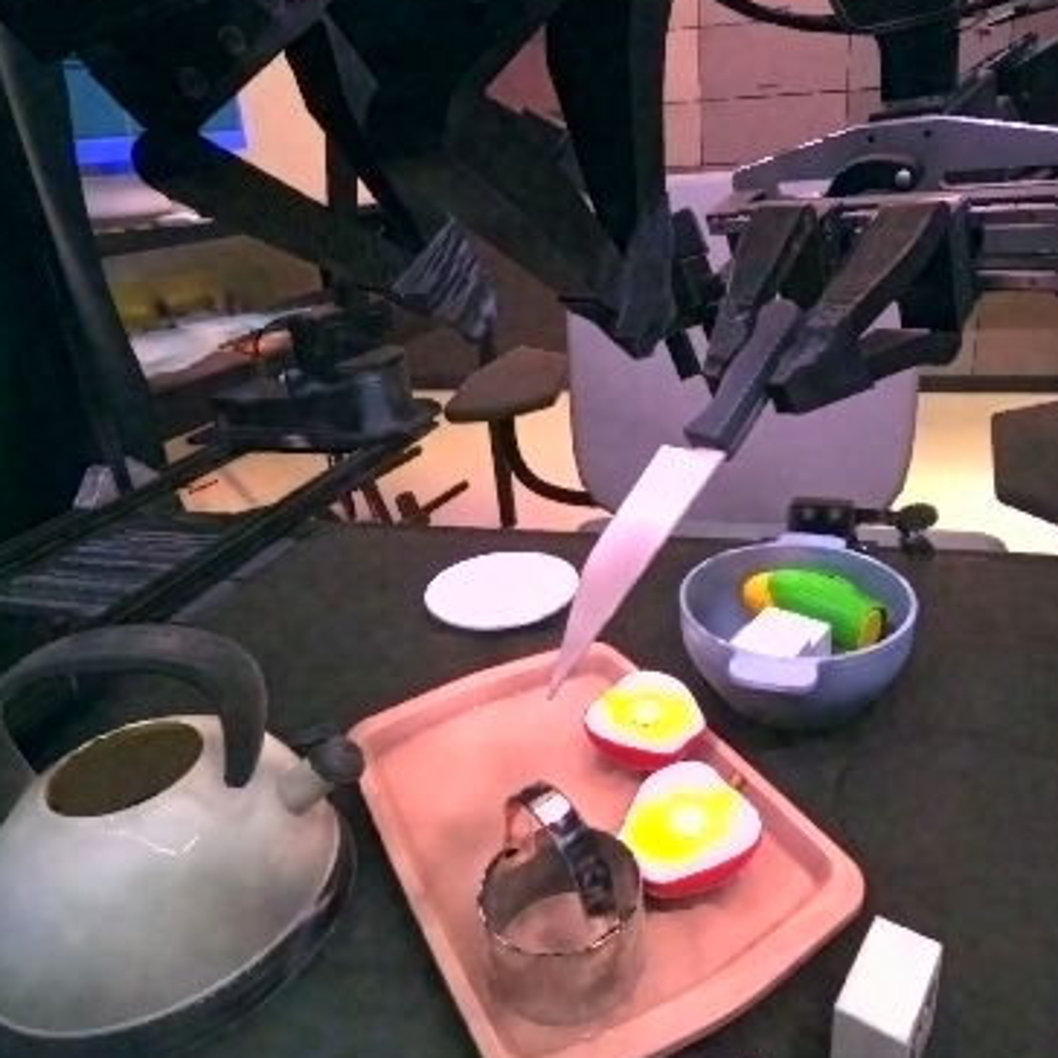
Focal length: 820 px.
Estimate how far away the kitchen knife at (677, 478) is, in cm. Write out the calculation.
Real span ≈ 12.1 cm
Opposite edges: (564, 634), (801, 308)
Apparent span = √((801 - 564)² + (634 - 308)²) = 403 px
Depth = focal length · real span / apparent span = 820 · 12.1 / 403 = 24.6 cm
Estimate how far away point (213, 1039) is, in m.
0.28
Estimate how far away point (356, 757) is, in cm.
31.0
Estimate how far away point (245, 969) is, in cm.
28.3
